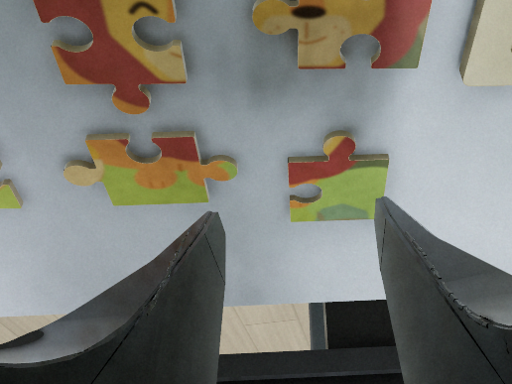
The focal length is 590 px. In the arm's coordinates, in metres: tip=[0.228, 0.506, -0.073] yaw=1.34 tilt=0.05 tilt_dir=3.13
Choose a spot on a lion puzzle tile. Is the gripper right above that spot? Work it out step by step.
Lion puzzle tile: pixel (178, 158)
Going straight down, the gripper lands at: (292, 123)
Offset right in the image ≈ -0.033 m
Offset up in the image ≈ -0.008 m
Image right, in the arm's axes = (cos(yaw), sin(yaw)) = (cos(1.34), sin(1.34)) = (0.229, 0.973)
Image up, in the arm's axes = (-sin(yaw), cos(yaw)) = (-0.973, 0.229)
Move = offset right × image right + offset up × image up = -0.033 × (0.229, 0.973) + (-0.008) × (-0.973, 0.229) = (0.000, -0.034) m
Goal = tip + move = (0.228, 0.506) + (0.000, -0.034) = (0.228, 0.472) m
Distance to move = √(0.000² + (-0.034)²) = 0.034 m
Lined up (within 0.02 m)? 0.034 ≥ 0.02, so no
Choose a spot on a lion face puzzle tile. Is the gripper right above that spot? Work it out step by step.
Lion face puzzle tile: pixel (334, 2)
Going straight down, the gripper lands at: (292, 123)
Offset right in the image ≈ 0.013 m
Offset up in the image ≈ 0.039 m
Image right, in the arm's axes = (cos(yaw), sin(yaw)) = (cos(1.34), sin(1.34)) = (0.229, 0.973)
Image up, in the arm's axes = (-sin(yaw), cos(yaw)) = (-0.973, 0.229)
Move = offset right × image right + offset up × image up = 0.013 × (0.229, 0.973) + 0.039 × (-0.973, 0.229) = (-0.035, 0.022) m
Goal = tip + move = (0.228, 0.506) + (-0.035, 0.022) = (0.193, 0.528) m
Distance to move = √((-0.035)² + 0.022²) = 0.041 m
Lined up (within 0.02 m)? 0.041 ≥ 0.02, so no
